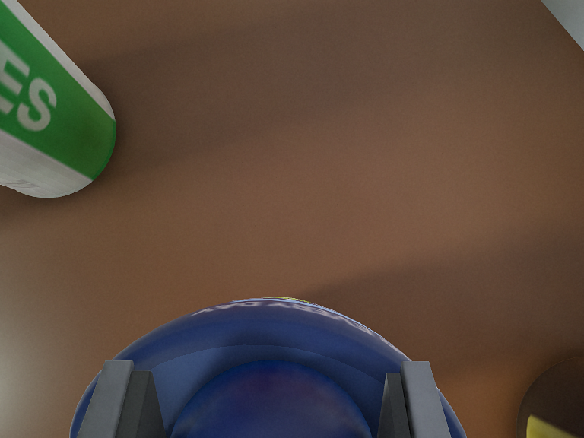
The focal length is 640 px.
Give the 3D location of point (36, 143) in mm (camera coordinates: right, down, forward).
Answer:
(-100, -29, 248)

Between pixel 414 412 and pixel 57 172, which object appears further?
pixel 57 172

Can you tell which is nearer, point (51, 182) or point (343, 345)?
point (343, 345)

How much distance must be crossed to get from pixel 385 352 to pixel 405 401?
0.099ft

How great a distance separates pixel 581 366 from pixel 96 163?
0.830 feet

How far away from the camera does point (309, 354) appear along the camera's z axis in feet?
0.388

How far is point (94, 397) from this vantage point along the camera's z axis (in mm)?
91

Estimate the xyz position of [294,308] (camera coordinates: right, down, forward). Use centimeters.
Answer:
(0.1, 1.8, 12.9)

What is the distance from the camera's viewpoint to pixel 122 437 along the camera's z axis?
0.086 meters

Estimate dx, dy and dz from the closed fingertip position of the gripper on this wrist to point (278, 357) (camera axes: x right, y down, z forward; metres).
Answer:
(0.001, -0.006, 0.016)

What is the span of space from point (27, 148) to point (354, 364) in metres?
0.180

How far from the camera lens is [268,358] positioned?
0.118 m

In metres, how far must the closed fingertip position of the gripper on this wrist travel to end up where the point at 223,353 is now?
0.019

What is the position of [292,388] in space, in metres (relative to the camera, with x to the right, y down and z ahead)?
(0.000, 0.026, 0.099)

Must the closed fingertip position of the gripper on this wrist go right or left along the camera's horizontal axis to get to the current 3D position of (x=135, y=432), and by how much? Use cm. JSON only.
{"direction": "left", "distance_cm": 1.8}

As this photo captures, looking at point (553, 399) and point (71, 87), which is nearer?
point (71, 87)

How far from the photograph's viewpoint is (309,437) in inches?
3.41

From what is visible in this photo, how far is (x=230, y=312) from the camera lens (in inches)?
4.92

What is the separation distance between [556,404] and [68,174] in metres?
0.246

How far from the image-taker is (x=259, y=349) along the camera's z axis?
118 mm

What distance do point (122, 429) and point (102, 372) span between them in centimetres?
1.0

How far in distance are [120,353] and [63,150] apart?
0.565 ft

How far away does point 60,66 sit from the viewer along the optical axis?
25.0 centimetres

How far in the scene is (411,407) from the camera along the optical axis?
3.51 inches

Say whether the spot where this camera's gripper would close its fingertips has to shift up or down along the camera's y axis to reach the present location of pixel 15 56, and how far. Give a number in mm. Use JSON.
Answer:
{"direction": "up", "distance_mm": 84}

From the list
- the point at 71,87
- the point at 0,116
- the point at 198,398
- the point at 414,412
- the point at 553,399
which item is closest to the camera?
the point at 414,412

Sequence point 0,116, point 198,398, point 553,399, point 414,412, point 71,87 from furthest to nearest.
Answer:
point 553,399 > point 71,87 > point 0,116 > point 198,398 > point 414,412
